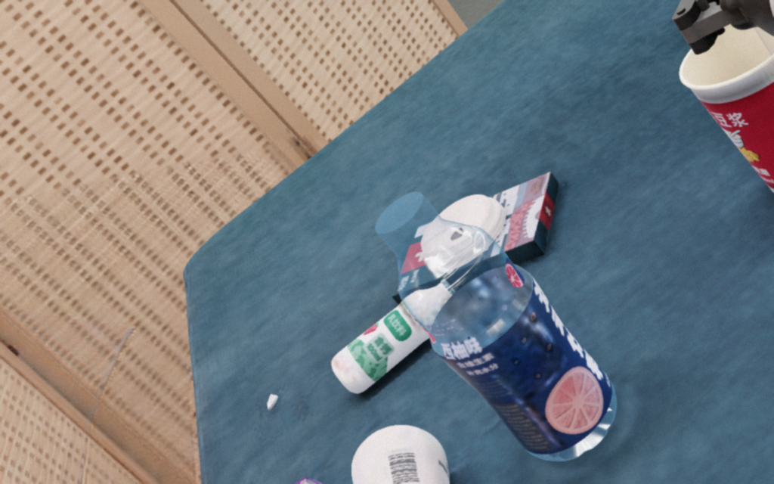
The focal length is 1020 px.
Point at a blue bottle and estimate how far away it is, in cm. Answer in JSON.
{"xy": [472, 288], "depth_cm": 57.0}
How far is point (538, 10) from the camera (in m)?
1.237
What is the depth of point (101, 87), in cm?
143.7
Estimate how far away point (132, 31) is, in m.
1.431
